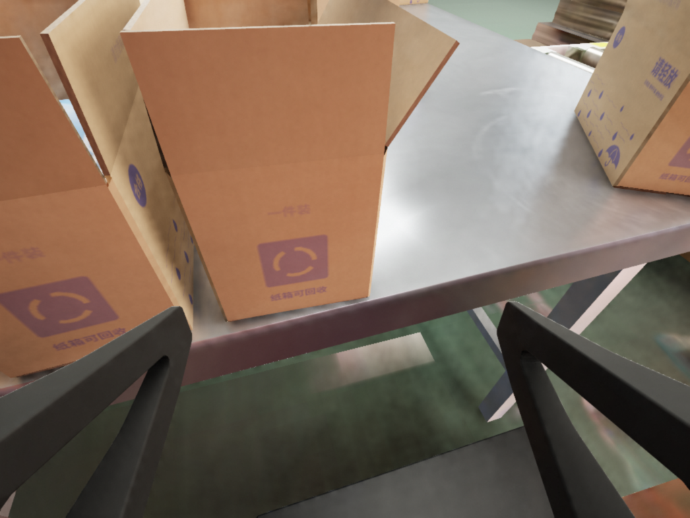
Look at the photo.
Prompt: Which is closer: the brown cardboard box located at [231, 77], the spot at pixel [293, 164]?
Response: The brown cardboard box located at [231, 77]

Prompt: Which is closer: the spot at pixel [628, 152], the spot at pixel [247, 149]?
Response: The spot at pixel [247, 149]

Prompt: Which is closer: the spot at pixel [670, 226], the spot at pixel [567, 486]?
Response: The spot at pixel [567, 486]

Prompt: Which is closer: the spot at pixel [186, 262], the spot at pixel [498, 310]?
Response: The spot at pixel [186, 262]

